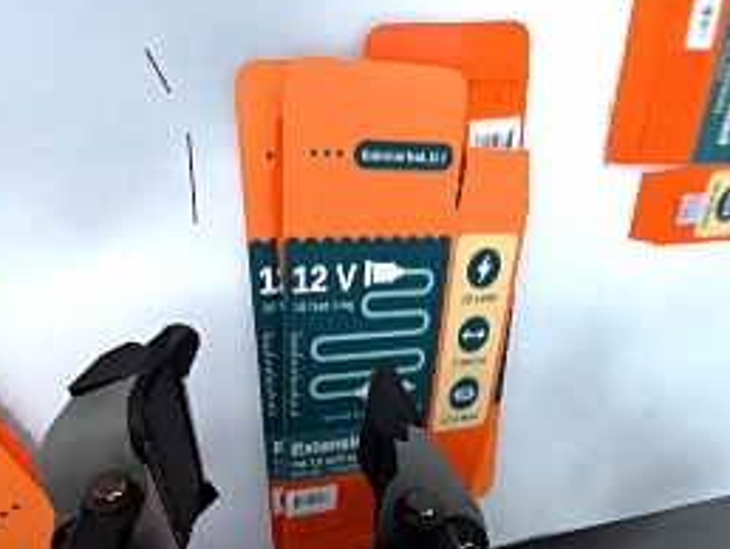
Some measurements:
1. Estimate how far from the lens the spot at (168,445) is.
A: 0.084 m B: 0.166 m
A
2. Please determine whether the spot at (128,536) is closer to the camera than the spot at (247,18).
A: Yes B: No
A
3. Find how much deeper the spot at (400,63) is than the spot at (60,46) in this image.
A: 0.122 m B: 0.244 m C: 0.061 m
C
